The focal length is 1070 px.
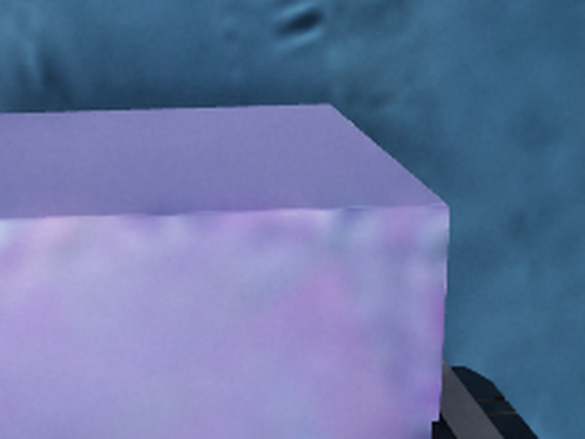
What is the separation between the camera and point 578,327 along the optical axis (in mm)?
234

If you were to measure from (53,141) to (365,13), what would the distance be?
0.261 ft

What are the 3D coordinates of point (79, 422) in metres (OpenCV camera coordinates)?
(-0.024, 0.023, 0.119)

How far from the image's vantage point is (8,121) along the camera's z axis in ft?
0.55

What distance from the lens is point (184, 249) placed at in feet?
0.38

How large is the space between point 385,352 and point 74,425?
1.41 inches

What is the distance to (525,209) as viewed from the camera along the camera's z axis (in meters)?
0.23

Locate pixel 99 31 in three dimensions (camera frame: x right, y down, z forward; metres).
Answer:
(-0.037, -0.036, 0.202)

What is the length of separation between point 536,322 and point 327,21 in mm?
78

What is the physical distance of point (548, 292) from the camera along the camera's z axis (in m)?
0.23

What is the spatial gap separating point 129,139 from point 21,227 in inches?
1.73

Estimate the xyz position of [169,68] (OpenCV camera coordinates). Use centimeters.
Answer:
(-2.4, -2.9, 20.6)

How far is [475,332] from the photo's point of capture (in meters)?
0.23

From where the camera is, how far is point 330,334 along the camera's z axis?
12.0 centimetres

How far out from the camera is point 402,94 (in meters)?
0.21

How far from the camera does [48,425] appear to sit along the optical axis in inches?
4.66

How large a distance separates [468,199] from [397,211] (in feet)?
0.35
